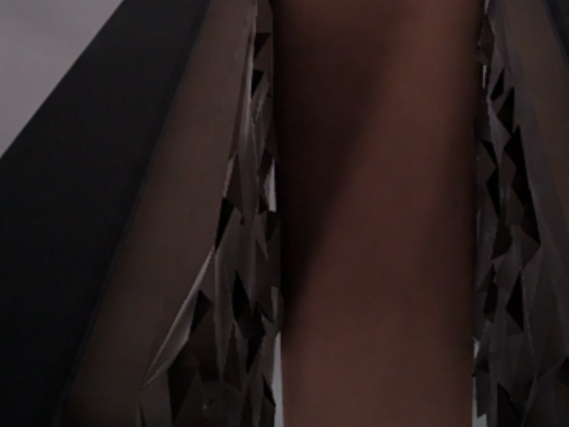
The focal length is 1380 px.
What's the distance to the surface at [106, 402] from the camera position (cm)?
3.9 cm

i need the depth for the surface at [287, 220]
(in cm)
8.3 cm

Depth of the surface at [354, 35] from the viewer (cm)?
7.8 cm

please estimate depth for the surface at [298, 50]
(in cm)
7.9 cm

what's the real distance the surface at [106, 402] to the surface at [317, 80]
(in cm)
4.3 cm

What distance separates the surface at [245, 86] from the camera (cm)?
6.5 cm

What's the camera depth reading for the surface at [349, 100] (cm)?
8.0 cm

